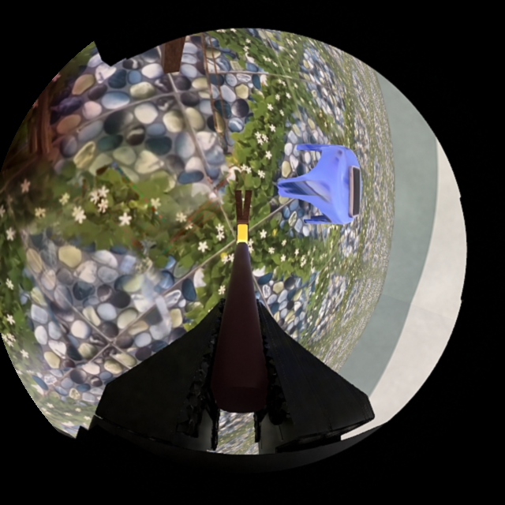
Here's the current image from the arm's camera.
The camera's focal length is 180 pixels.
tool tip to the blue plastic stool seen at [324, 177] along axis: 32.6 cm
end effector centering move for the black phone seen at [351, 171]: Right 26.1 cm / up 8.7 cm
the blue plastic stool seen at [324, 177] horizontal side vs hand: Right
distance from camera to the black phone: 38.0 cm
Gripper-view vertical move to the blue plastic stool seen at [324, 177]: Up
